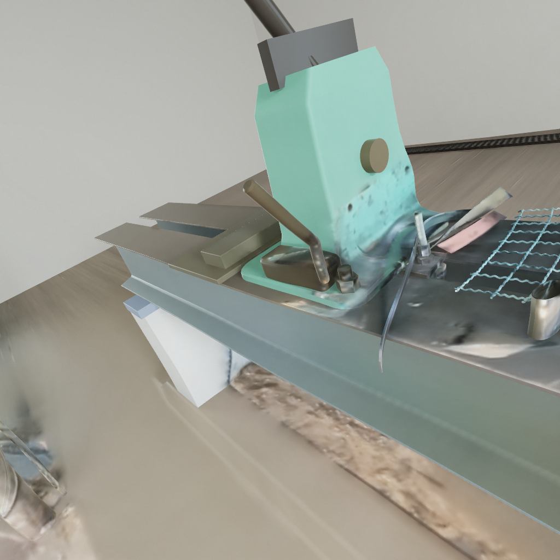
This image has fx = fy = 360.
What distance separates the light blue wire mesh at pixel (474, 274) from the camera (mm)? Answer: about 524 millimetres
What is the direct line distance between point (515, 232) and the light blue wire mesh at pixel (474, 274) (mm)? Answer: about 165 millimetres
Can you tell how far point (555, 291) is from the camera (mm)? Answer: about 436 millimetres
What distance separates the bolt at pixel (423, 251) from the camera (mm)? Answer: about 608 millimetres
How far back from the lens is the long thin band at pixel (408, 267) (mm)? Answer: about 581 millimetres
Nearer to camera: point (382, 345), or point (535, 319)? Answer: point (535, 319)
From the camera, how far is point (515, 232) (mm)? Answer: about 615 millimetres
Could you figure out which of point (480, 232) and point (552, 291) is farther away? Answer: point (480, 232)
